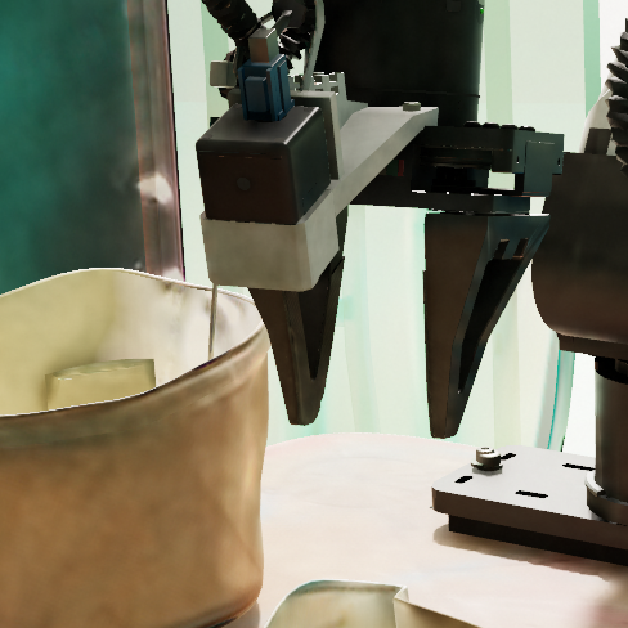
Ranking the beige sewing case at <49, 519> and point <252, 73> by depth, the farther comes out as the beige sewing case at <49, 519>.
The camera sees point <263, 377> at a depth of 817 mm.
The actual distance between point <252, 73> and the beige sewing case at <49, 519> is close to 225 mm.
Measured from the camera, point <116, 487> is 782 mm away.
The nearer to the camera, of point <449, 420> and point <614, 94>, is point <614, 94>.
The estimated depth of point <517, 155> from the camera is 674 mm.
